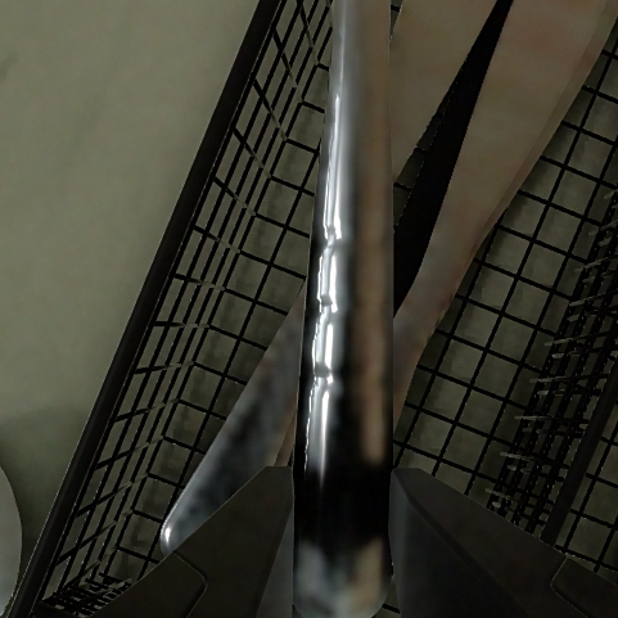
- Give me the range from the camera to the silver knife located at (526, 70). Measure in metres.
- 0.185 m
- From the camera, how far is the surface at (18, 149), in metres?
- 0.181 m
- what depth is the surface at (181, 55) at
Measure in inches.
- 7.3 in
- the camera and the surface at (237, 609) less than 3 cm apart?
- Nope
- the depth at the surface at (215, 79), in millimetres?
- 186 mm
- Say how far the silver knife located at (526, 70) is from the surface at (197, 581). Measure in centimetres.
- 15.5 cm
